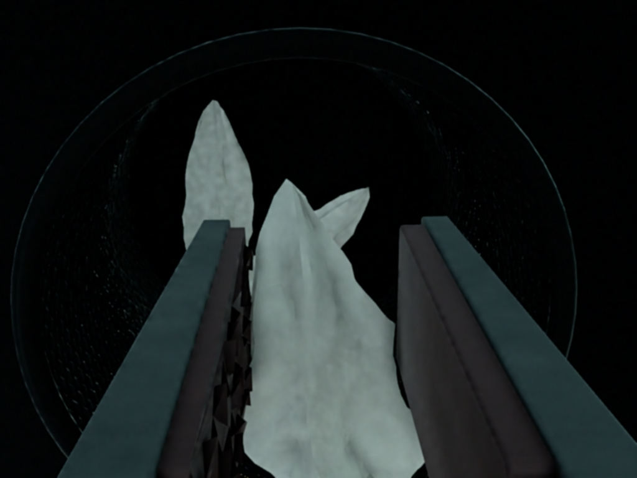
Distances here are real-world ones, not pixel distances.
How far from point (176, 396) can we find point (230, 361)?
0.043 feet

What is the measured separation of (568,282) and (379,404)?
0.142 ft

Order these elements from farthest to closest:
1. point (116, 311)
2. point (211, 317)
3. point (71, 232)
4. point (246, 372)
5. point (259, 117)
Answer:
point (259, 117) → point (116, 311) → point (71, 232) → point (246, 372) → point (211, 317)

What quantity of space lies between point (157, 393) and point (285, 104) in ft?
0.505

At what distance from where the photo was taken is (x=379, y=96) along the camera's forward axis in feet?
0.668

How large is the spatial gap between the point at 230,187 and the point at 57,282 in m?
0.073

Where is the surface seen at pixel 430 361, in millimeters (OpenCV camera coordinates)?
(11, 12, 76)

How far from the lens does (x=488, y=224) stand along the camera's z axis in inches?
6.30

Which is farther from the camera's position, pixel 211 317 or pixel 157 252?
pixel 157 252

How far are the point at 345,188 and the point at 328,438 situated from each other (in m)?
0.118

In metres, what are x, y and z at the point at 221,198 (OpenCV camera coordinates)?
(-0.026, -0.011, 0.201)

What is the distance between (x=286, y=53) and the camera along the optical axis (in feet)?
0.363

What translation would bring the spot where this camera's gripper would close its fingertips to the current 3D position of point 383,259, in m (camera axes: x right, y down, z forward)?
(0.017, -0.001, 0.116)

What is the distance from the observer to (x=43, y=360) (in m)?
0.122

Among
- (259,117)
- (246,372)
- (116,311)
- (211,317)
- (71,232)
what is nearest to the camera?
(211,317)

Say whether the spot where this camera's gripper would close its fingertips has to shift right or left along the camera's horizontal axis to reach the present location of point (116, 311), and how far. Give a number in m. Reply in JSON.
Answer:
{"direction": "left", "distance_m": 0.046}

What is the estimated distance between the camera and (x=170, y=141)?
7.97 inches

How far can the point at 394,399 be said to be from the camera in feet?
0.329

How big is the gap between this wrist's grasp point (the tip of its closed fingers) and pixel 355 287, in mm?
4

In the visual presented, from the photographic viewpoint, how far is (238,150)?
0.651 ft

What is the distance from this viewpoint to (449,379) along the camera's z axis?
0.217 feet

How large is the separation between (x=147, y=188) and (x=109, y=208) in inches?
1.15

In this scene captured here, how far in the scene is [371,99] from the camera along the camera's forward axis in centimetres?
20.4

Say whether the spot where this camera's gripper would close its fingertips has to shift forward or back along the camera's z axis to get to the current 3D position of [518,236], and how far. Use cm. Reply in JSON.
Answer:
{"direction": "forward", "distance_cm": 4.1}

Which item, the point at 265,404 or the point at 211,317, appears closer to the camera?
the point at 211,317

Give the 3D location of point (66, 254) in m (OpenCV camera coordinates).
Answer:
(-0.046, 0.003, 0.140)
